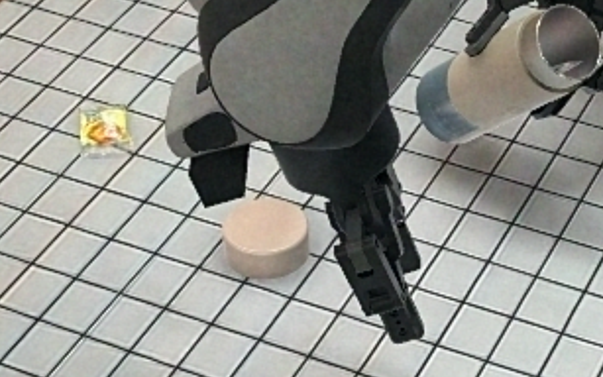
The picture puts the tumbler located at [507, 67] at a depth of 1.19m.
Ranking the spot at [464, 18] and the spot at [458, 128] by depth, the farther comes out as the spot at [464, 18].
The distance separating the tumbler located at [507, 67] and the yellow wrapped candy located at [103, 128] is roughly 0.36m.
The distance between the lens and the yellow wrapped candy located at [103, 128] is 1.37m.
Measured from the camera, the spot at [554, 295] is 1.21m away.
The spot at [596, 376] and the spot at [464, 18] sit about 0.45m from each other.
